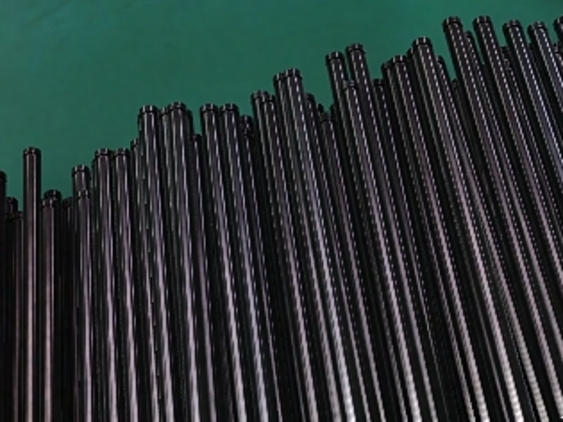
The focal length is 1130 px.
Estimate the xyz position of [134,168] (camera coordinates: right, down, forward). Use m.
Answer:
(-0.060, -0.017, 0.463)

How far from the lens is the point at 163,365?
15.27 inches

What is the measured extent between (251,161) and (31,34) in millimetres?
220

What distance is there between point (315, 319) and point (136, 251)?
0.318ft

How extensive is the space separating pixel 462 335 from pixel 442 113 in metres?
0.086

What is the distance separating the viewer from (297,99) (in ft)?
1.383

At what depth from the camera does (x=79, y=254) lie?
0.467m

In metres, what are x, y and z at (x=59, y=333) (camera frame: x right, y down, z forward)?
(-0.088, 0.049, 0.453)

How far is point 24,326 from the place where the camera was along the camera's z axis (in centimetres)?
45.5

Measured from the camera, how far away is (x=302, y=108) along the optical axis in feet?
1.376

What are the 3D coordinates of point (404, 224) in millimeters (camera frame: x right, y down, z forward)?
(44, 5, 404)

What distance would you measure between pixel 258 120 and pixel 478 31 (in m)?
0.094

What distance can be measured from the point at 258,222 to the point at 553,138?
0.371ft

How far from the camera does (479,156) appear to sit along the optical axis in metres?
0.405

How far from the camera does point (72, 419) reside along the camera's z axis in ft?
1.462

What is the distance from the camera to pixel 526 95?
42.6 centimetres

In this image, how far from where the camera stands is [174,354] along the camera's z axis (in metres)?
0.390

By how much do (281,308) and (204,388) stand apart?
0.042m
